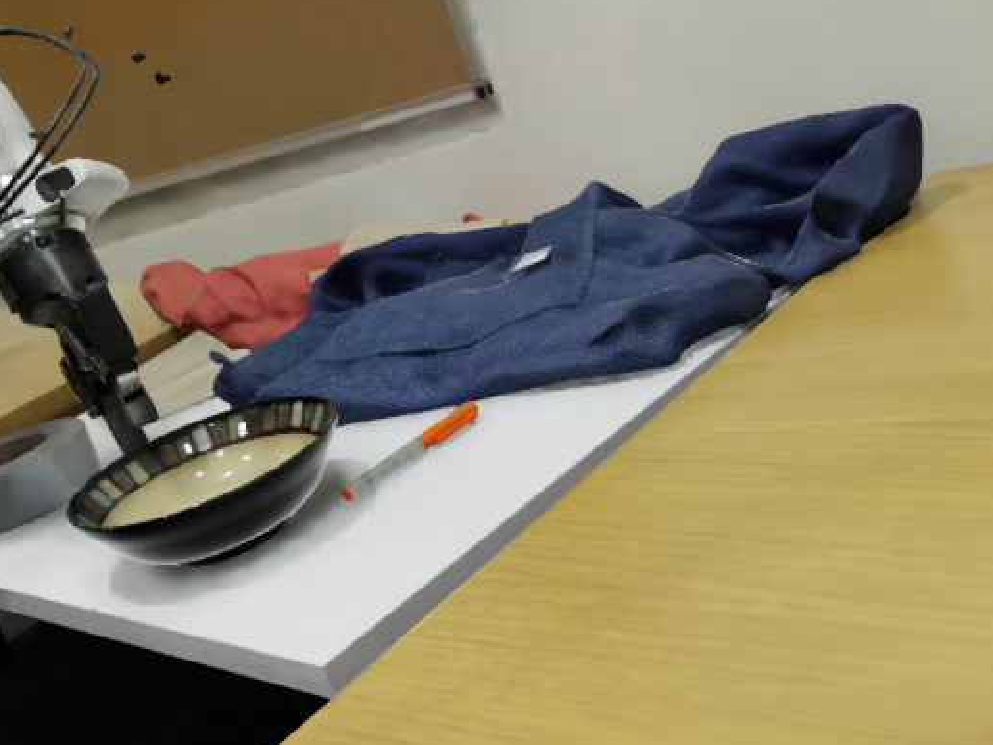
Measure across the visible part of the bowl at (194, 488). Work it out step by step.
Physical size ≈ 16.7 cm
Opposite edges: (92, 538), (330, 442)
Size in pixels = √((330 − 92)² + (538 − 442)²) = 257 px
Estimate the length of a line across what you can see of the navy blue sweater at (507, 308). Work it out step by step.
Physical size ≈ 62.9 cm
Opposite edges: (217, 396), (919, 184)
Size in pixels = √((919 − 217)² + (396 − 184)²) = 733 px
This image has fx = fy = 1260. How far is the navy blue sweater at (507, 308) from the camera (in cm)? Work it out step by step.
Depth = focal length × physical size / size in pixels = 1260 × 62.9 / 733 = 108.1 cm
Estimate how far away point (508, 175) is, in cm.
155.9
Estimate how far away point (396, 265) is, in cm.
133.1
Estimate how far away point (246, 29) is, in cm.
173.0
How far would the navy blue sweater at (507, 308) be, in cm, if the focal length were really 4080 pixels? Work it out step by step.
Depth = focal length × physical size / size in pixels = 4080 × 62.9 / 733 = 350.1 cm
